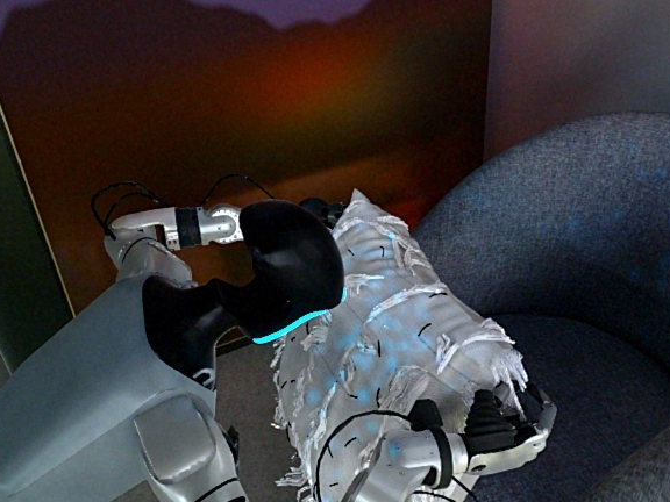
- Give me the depth of the point at column 464, row 188. Use m.
- approximately 1.279 meters
- Give me the depth of the point at column 108, row 440. Use m.
- approximately 0.693 meters
- Give me the depth of the point at column 73, row 365. Use m.
- approximately 0.743 meters
- Give me the depth of the point at column 641, row 410. Use m.
- approximately 1.138 meters
- Give me the depth of the point at column 581, row 128. Use m.
- approximately 1.234 meters
- Give me the depth of the point at column 333, row 292. Use m.
- approximately 0.727 meters
- What depth does the camera see the point at column 43, row 258 at, in m?
- approximately 1.541 meters
